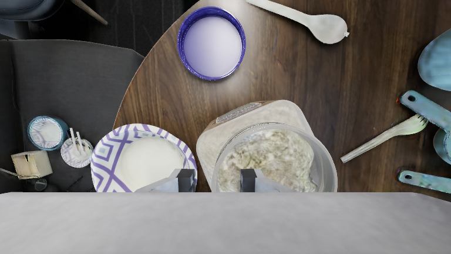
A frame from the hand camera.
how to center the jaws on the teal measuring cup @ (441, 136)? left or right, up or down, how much right 0.33 m, then up 0.01 m
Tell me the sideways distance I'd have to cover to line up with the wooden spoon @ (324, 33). right 0.15 m
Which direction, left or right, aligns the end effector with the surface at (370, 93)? right
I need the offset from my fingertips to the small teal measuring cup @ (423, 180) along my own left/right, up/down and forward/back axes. right 0.32 m, then down 0.07 m, then forward 0.13 m
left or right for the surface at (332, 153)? right
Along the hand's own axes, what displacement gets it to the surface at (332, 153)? right 0.18 m, then down 0.03 m, then forward 0.14 m
